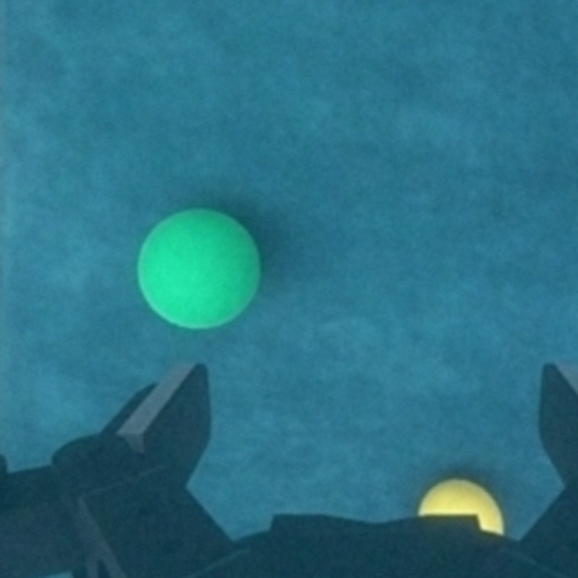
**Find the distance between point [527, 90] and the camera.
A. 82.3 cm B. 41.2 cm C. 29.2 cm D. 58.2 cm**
C

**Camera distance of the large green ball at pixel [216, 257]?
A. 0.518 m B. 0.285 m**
B

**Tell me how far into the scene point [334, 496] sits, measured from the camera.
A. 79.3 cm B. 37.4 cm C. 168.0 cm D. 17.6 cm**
B

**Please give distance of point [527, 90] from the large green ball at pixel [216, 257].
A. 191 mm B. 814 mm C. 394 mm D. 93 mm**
A

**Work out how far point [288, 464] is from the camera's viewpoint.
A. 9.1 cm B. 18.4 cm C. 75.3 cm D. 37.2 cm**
D

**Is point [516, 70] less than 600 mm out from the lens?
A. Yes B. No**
A

